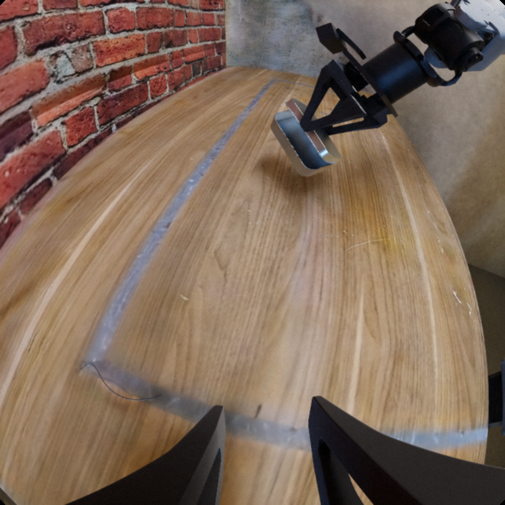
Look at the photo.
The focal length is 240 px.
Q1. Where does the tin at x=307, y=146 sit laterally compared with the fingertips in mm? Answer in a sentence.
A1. My estimate is 71 millimeters right.

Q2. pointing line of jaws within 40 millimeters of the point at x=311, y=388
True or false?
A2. false

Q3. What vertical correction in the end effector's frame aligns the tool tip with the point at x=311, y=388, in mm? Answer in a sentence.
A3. It's 79 millimeters down.

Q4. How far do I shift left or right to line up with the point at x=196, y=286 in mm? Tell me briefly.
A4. 62 millimeters left.

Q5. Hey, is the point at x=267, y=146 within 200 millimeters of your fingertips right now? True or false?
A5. false

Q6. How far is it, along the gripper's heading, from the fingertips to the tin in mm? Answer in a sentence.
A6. It's 262 millimeters.

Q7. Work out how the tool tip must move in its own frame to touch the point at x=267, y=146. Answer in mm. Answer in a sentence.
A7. Move 24 millimeters right, 209 millimeters up and 383 millimeters forward.

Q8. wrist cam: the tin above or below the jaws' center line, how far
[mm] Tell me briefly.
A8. Around 172 millimeters up, I think.

